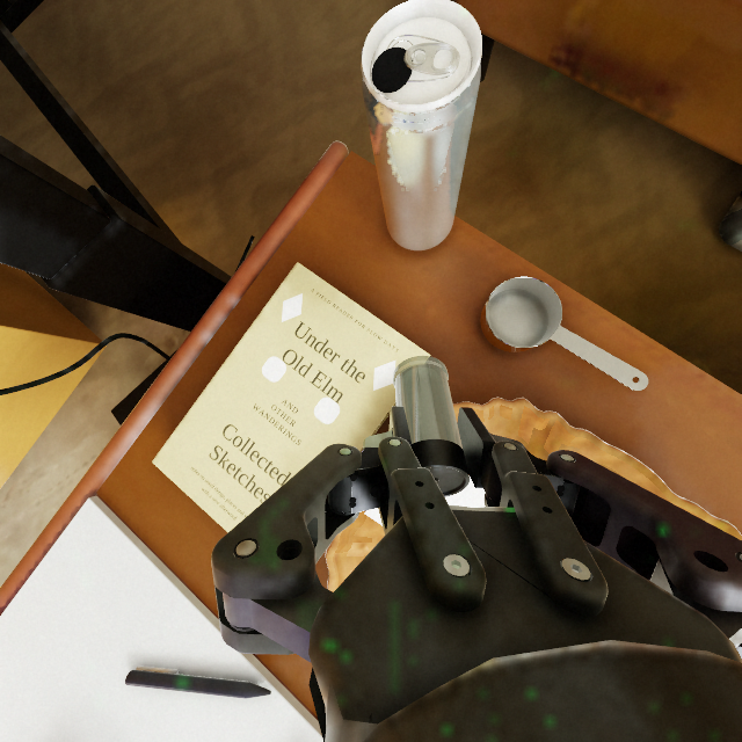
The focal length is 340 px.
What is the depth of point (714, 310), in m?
0.664
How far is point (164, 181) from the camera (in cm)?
87.5
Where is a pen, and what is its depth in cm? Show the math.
Location: (135, 676)
Endpoints: (127, 674), (271, 691)
Apparent size = √((271 − 127)² + (691 − 674)²) = 145 px
Real size ≈ 12.5 cm
Depth = focal length × real size ÷ apparent size = 340 × 12.5 ÷ 145 = 29.3 cm
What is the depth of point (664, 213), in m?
0.693
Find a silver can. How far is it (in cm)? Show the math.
Location: (421, 148)
Endpoints: (368, 125), (471, 125)
Apparent size = 471 − 368 = 103 px
Real size ≈ 5.4 cm
Depth = focal length × real size ÷ apparent size = 340 × 5.4 ÷ 103 = 17.8 cm
